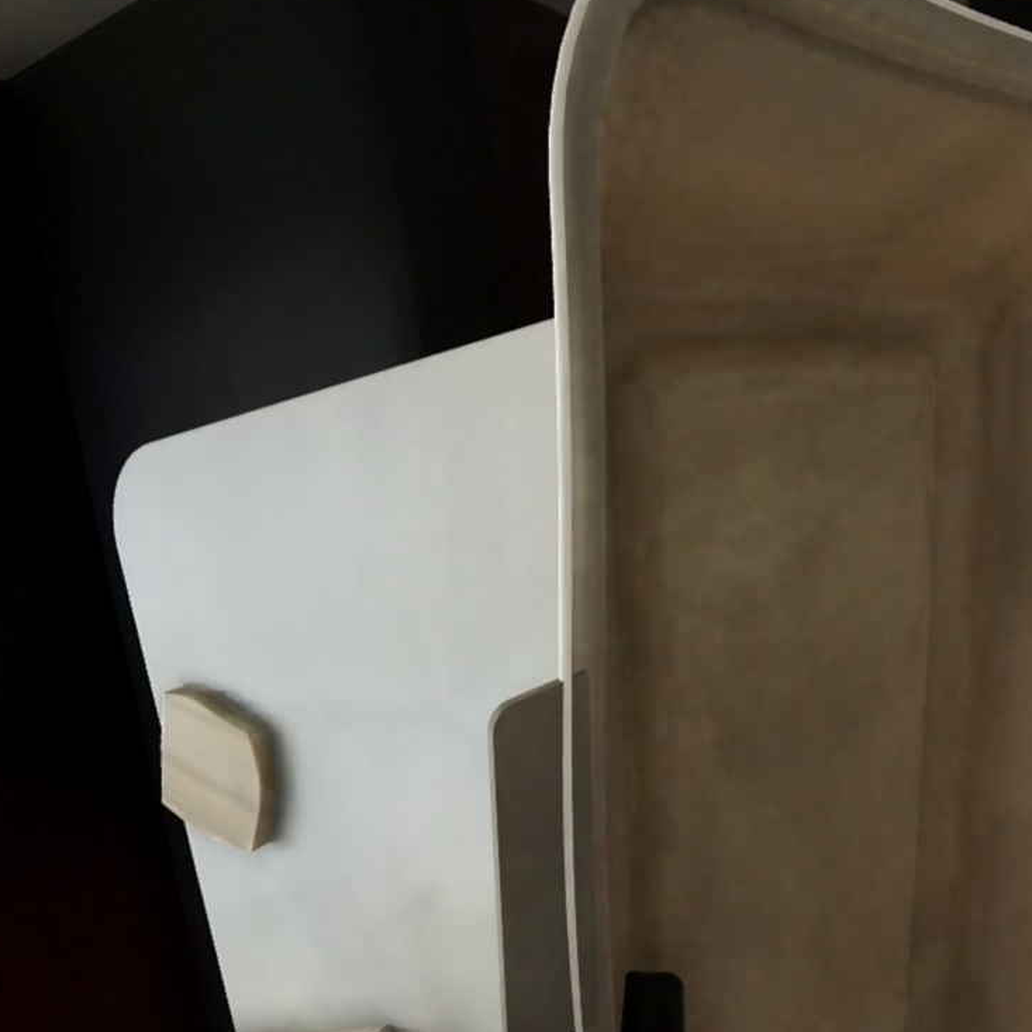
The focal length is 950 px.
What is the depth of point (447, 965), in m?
0.377
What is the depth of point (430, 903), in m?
0.376
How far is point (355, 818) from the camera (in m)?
0.391
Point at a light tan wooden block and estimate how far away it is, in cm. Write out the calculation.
Location: (220, 791)
Opposite edges: (218, 698), (218, 841)
Size in the image = 841 - 698 = 143 px
Real size ~ 6.6 cm
Depth = focal length * real size / size in the image = 950 * 6.6 / 143 = 43.8 cm
